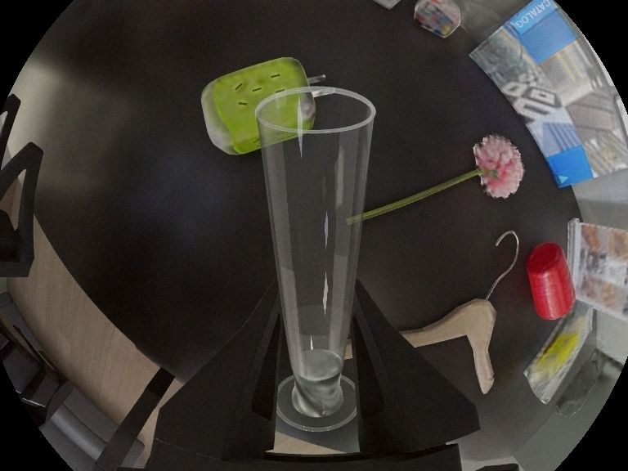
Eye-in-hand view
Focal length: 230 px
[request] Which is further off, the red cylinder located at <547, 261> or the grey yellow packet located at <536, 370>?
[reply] the grey yellow packet
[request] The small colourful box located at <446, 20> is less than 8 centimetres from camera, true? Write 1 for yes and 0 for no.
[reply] 0
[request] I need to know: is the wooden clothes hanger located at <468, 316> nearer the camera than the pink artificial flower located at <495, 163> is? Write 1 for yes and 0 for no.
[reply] 0
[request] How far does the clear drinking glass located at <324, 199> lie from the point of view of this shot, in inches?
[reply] 2.8 inches
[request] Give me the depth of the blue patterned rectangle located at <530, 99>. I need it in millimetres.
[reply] 165 millimetres
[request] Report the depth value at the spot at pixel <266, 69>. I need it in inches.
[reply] 4.9 inches
